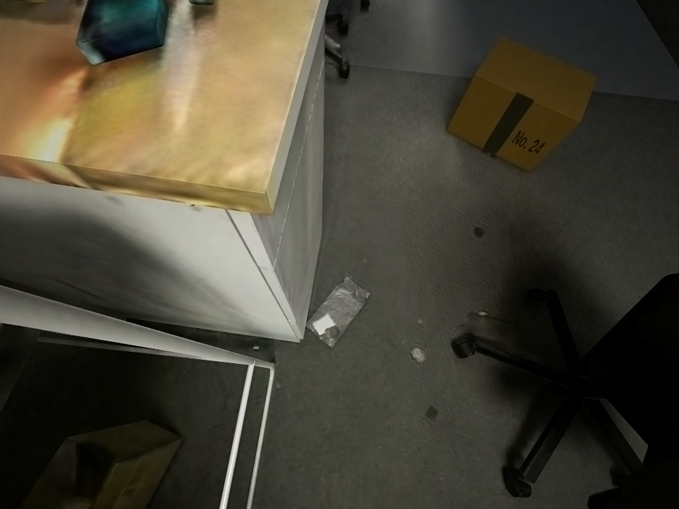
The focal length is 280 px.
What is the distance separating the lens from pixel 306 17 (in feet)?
0.79

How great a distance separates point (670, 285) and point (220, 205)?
983 millimetres

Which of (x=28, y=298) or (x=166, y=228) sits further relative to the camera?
(x=166, y=228)

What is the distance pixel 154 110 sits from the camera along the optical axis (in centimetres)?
18.9

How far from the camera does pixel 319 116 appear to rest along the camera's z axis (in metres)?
0.50

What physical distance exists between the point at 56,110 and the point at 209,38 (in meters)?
0.12

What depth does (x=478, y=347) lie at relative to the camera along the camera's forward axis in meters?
0.94

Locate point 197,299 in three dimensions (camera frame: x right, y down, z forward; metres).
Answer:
(-0.262, 0.082, 0.524)

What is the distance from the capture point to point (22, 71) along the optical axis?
195 millimetres

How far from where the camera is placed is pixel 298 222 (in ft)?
1.44

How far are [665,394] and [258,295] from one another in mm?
802

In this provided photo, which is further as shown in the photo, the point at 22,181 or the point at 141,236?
the point at 141,236

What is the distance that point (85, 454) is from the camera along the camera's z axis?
0.60 m

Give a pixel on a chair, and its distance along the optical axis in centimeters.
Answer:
(652,404), 55.0 centimeters

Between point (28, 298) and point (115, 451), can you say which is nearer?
point (28, 298)

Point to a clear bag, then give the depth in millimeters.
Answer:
[334,313], 1044 millimeters

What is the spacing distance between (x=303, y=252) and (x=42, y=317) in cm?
42.3

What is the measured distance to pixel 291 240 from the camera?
1.318 ft

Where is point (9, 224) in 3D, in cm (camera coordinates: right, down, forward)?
(-33.8, -3.1, 29.2)
